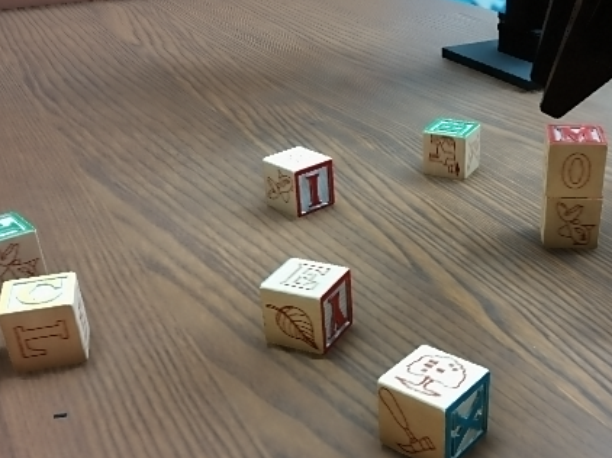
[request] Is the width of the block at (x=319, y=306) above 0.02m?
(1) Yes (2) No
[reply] 1
